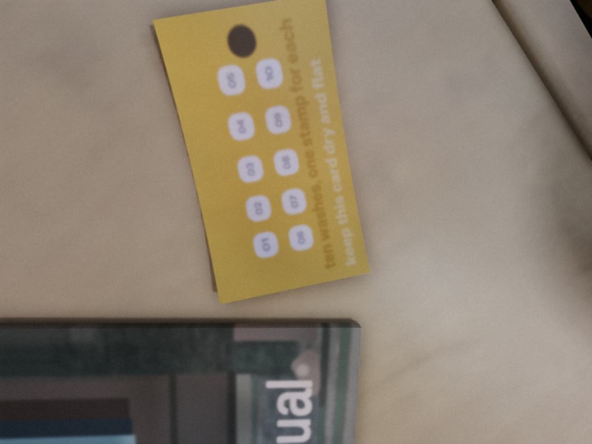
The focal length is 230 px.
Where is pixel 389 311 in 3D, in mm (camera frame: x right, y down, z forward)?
(35, 34, 86)

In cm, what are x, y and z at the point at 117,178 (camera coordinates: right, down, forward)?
(-5.9, -1.4, 7.6)

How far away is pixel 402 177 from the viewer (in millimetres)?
82

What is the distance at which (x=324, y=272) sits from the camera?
78mm

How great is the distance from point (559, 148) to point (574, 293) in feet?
0.185

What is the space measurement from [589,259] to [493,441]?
8.2 centimetres

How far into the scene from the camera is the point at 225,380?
0.264 feet

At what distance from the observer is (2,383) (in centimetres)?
7.6

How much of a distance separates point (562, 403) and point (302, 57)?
0.550 feet

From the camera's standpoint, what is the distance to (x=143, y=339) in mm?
77

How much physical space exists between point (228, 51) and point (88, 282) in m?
0.089

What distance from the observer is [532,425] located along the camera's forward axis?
0.094m

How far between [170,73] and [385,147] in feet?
0.241

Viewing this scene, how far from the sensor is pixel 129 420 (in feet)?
0.261

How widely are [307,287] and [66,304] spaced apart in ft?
0.274

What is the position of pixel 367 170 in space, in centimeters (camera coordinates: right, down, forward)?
(2.5, -1.8, 8.1)

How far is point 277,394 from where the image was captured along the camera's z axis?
8.2cm

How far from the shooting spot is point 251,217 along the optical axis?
7.7 cm
